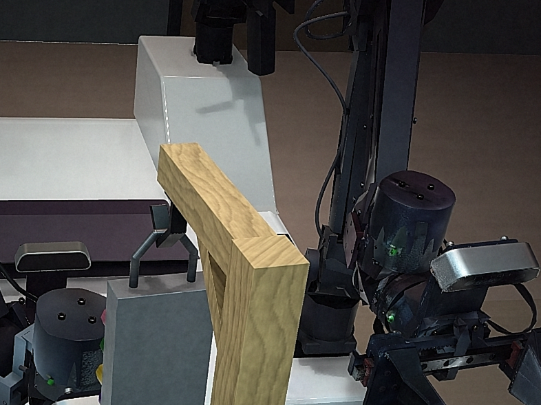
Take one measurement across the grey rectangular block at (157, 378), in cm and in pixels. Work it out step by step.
Actual size: about 5.5 cm
Endpoints: (102, 375), (207, 381)
Size in pixels = sqrt((207 - 102)^2 + (381 - 375)^2) = 105 px
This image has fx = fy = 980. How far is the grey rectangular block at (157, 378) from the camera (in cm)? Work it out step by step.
Distance from the camera = focal length * actual size / size in pixels = 980 * 5.5 / 105 = 51.3 cm
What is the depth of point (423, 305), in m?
0.72
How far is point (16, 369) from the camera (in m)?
0.72
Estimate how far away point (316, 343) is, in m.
1.07
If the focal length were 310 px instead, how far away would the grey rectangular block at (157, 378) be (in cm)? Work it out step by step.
Distance from the camera = focal length * actual size / size in pixels = 310 * 5.5 / 105 = 16.2 cm
